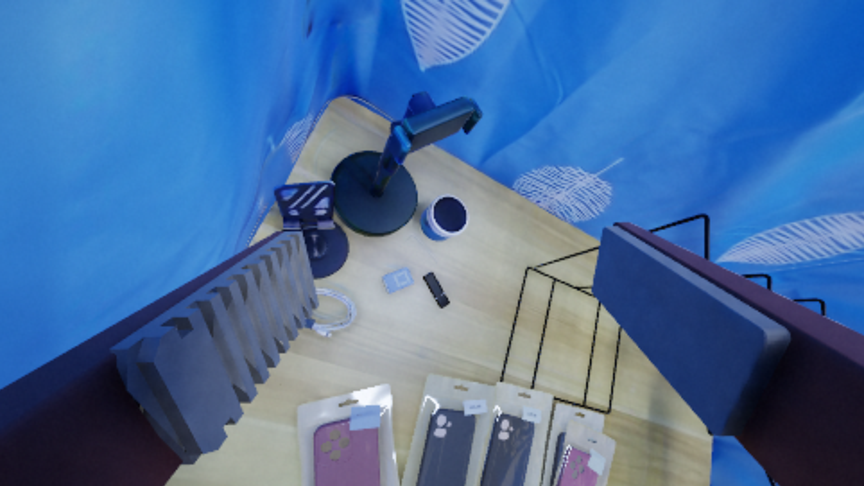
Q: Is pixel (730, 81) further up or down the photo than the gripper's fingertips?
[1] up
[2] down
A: 1
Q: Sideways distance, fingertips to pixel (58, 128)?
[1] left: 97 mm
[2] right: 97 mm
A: 1
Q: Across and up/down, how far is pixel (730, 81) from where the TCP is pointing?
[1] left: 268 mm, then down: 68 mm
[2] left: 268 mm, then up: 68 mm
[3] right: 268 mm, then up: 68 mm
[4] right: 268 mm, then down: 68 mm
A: 3
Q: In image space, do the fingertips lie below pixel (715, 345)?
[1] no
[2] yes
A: 1
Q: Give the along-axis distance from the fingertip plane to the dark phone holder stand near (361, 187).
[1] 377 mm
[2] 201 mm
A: 1
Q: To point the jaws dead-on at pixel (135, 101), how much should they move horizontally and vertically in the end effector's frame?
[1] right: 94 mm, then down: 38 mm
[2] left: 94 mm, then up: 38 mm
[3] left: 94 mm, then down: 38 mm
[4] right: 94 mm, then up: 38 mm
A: 2
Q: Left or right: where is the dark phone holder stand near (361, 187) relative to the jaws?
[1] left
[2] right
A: 1
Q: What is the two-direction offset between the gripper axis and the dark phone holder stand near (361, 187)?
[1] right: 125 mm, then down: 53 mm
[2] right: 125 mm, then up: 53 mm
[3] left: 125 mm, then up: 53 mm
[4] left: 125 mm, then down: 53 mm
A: 4
